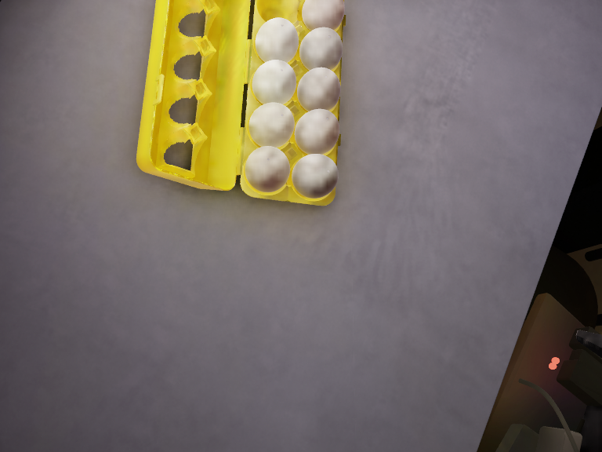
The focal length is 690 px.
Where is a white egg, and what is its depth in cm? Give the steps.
Position in the image: (313, 46)
Edges: (299, 49), (342, 49)
Apparent size = 342 − 299 = 43 px
True size ≈ 4.2 cm
Distance from the camera = focal length × true size / apparent size = 690 × 4.2 / 43 = 67.4 cm
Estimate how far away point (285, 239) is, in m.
0.666
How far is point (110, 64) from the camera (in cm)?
65.8
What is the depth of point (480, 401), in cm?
68.2
